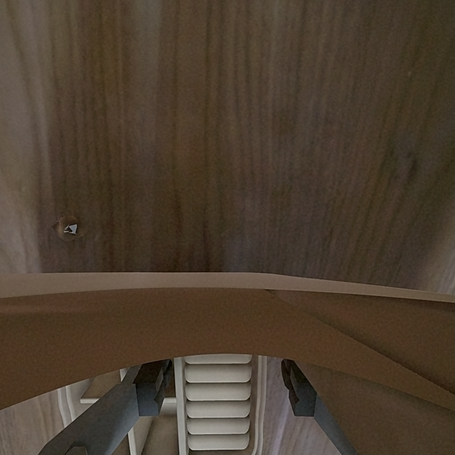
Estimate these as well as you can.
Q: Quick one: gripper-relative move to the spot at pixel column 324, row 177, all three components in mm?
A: 55 mm right; 96 mm up; 20 mm forward
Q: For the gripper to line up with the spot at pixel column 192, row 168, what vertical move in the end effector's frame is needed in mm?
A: 101 mm up
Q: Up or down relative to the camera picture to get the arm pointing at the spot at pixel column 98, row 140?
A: up
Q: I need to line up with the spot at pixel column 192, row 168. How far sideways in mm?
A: 19 mm left
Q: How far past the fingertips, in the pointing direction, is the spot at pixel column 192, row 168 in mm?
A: 19 mm
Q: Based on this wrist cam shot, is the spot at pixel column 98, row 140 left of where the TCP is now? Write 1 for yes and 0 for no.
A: 1
